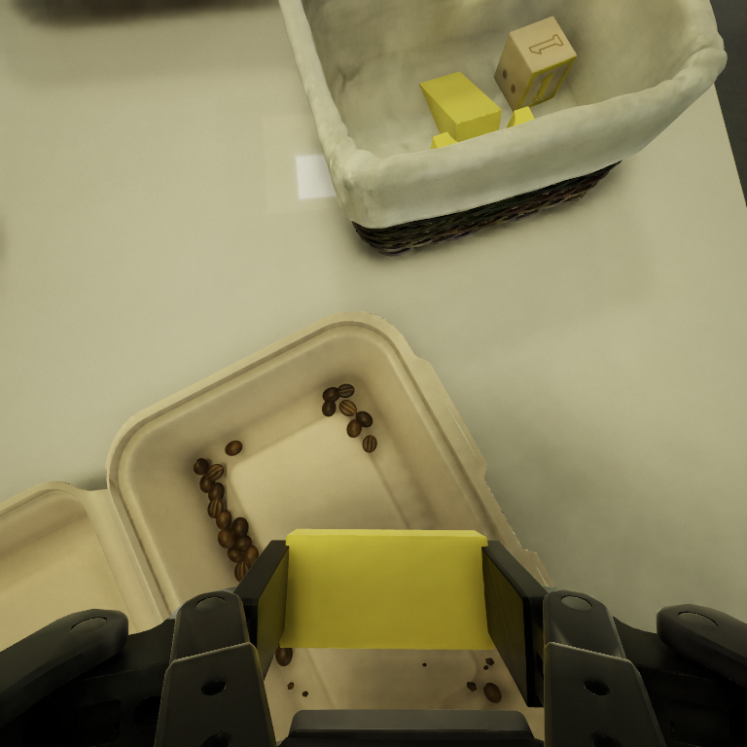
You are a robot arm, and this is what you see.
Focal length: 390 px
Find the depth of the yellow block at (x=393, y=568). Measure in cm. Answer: 11.1
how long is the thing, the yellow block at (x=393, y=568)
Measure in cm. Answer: 5.6
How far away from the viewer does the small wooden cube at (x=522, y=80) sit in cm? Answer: 23.3
